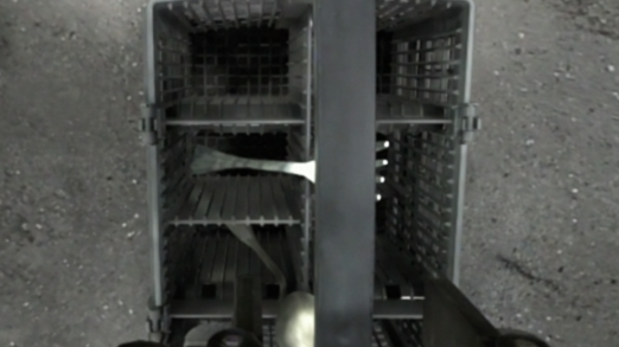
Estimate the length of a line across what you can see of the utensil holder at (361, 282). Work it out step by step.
Actual span ~ 15.2 cm
Edges: (147, 203), (463, 203)
Span in pixels = 463 - 147 = 316 px
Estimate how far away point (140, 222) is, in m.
0.371
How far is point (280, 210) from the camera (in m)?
0.272
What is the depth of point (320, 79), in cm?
14.3
